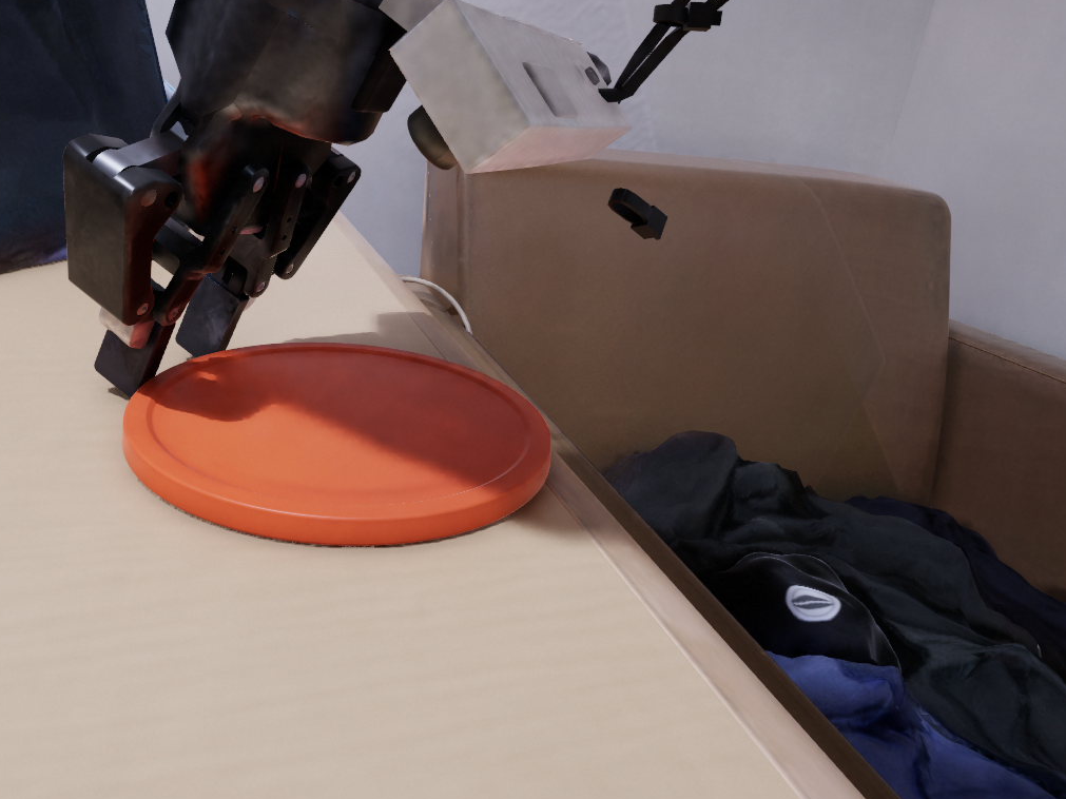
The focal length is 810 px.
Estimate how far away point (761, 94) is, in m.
1.005
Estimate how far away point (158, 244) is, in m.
0.287
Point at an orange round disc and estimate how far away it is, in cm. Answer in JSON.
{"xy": [401, 448], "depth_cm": 28.5}
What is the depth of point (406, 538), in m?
0.242
